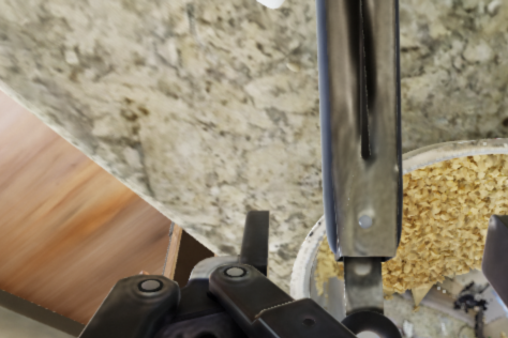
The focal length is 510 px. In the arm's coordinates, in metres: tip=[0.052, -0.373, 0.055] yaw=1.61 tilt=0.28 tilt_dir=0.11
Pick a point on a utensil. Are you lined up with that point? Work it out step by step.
Utensil: pixel (374, 94)
Where the gripper would land: (365, 191)
Gap right in the picture ~ 0.001 m
Gap up in the picture ~ 0.032 m
Picture right, in the arm's axes = (cos(yaw), sin(yaw)) = (cos(1.61), sin(1.61)) = (-0.039, 0.999)
Picture up, in the arm's axes = (-sin(yaw), cos(yaw)) = (-0.999, -0.039)
Move = gap right * picture right + gap up * picture up = 0.001 * (-0.039, 0.999) + 0.032 * (-0.999, -0.039) = (-0.032, 0.000) m
New position = tip + move = (0.052, -0.373) + (-0.032, 0.000) = (0.020, -0.373) m
Distance to move = sqrt((-0.032)**2 + 0.000**2) = 0.032 m
Lined up (within 0.02 m)? 0.032 >= 0.02, so no
